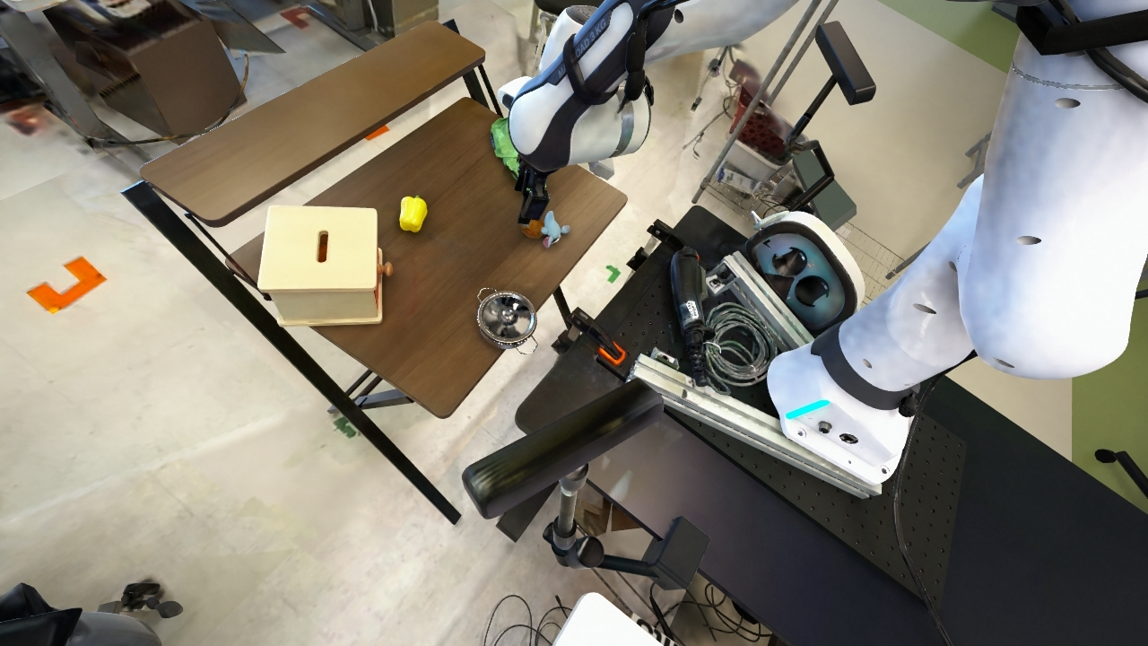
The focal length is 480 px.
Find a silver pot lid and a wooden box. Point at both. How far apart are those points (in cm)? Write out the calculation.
Silver pot lid: at (506, 308), depth ≈ 81.2 cm
Wooden box: at (351, 265), depth ≈ 69.9 cm
Gap in the image plane ≈ 21.8 cm
Depth gap = 81.2 - 69.9 = 11.3 cm
Total distance = √(gap in the image plane² + depth gap²) = √(21.8² + 11.3²) = 24.6 cm
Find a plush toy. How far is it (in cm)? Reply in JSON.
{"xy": [544, 226], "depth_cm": 93.1}
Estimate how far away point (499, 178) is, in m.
1.003
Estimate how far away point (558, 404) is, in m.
0.704
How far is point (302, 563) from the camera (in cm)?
117.3
